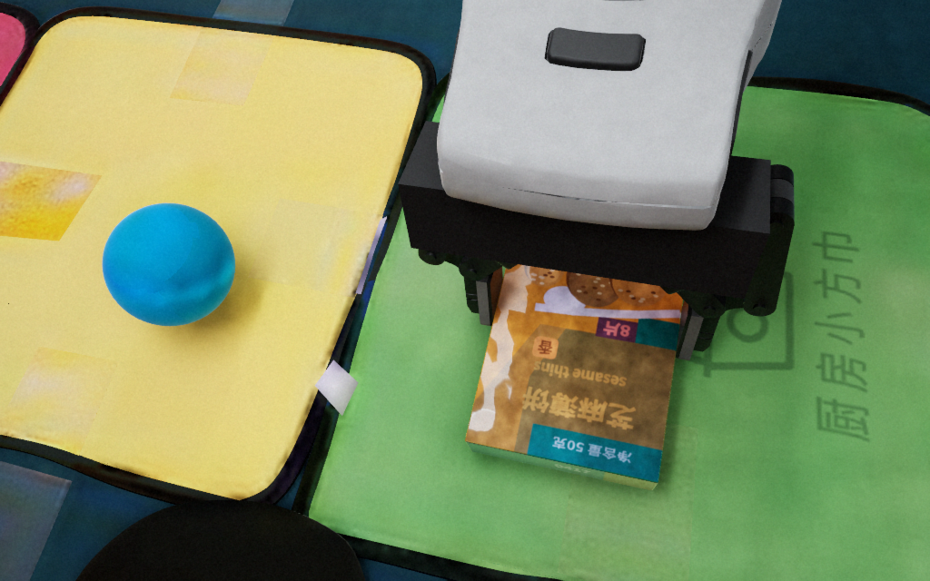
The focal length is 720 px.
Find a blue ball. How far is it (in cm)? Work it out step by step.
Location: (169, 244)
Opposite edges: (168, 203), (168, 325)
Apparent size = 325 - 203 = 122 px
Physical size ≈ 6.1 cm
Distance from the camera = focal length · physical size / apparent size = 720 · 6.1 / 122 = 36.0 cm
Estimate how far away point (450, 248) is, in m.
0.198
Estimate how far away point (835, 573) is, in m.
0.302
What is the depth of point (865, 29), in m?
0.412
